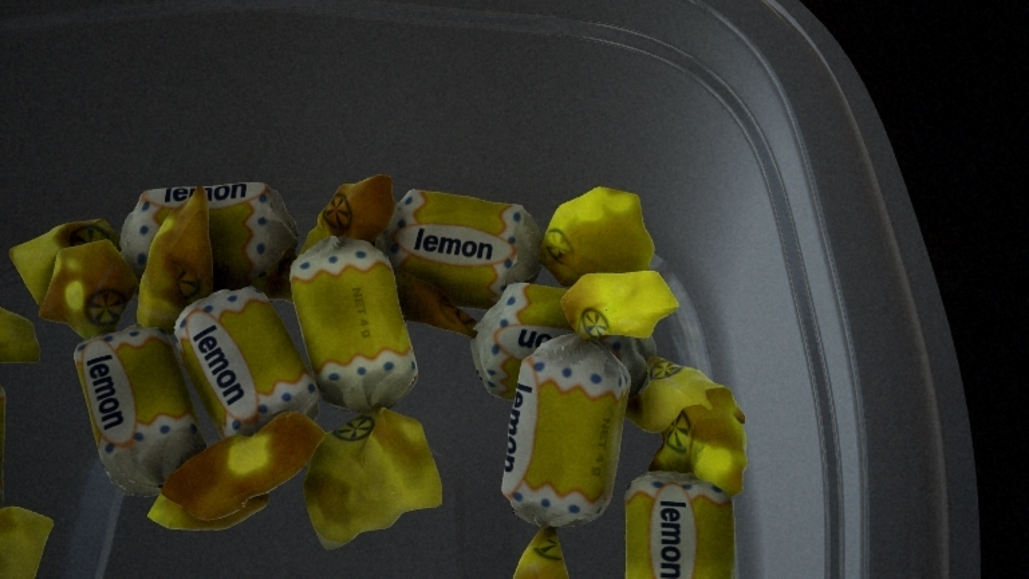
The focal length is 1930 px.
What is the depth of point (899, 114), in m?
0.319
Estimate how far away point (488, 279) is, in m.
0.287
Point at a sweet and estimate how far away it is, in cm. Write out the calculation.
Pixel: (146, 428)
Edge pixels: (91, 421), (180, 367)
Size in pixels = √((180 - 91)² + (421 - 367)²) = 104 px
Physical size ≈ 1.5 cm
Depth = focal length · physical size / size in pixels = 1930 · 1.5 / 104 = 27.8 cm
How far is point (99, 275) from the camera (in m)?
0.283
